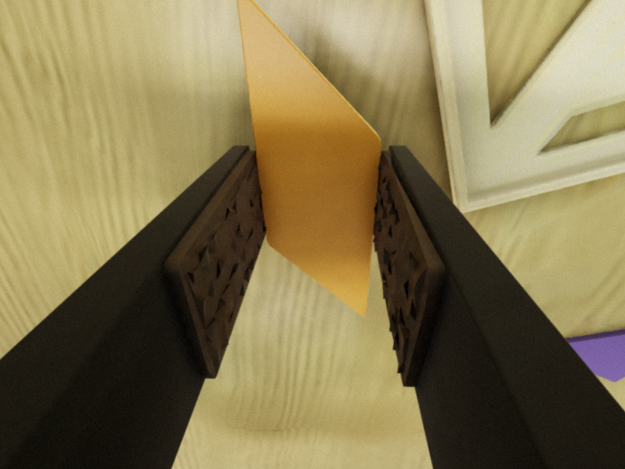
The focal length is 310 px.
[request] How far ahead of your fingertips is the purple medium triangle @ 603,353, counting only the way the gripper faces? Round it. Say it as you would aloud.
[reply] three centimetres
[request] How far ahead of your fingertips is the tangram board @ 571,83, counting only the way the gripper faces? Round it. Say it as you would aloud.
[reply] three centimetres
[request] State whether the tangram board @ 571,83 appears left or right of the gripper.
[reply] right
[request] lateral delta fingertips to the purple medium triangle @ 603,353
Round it. Say it as you would aloud.
[reply] right by fourteen centimetres
